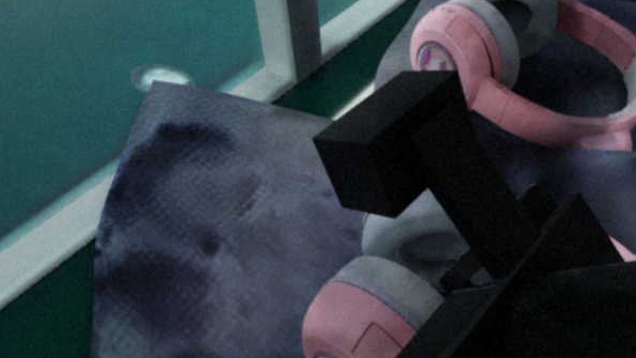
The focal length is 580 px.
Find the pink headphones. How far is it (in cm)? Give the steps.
Pixel: (478, 37)
Opposite edges: (448, 1), (632, 128)
Size in the image = sqrt((632 - 448)**2 + (128 - 1)**2) = 224 px
Real size ~ 17.4 cm
Distance = focal length * real size / size in the image = 580 * 17.4 / 224 = 45.1 cm
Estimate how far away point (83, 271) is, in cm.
39.0
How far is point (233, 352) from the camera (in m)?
0.34
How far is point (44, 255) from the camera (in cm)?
39.6
